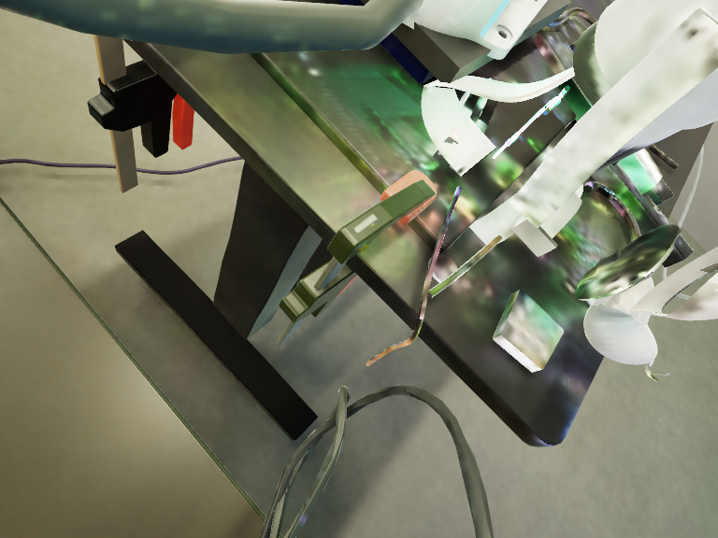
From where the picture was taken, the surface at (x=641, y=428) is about 1.40 m away.
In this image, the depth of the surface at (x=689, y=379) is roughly 1.56 m.
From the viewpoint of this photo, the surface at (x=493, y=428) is 1.22 m away.
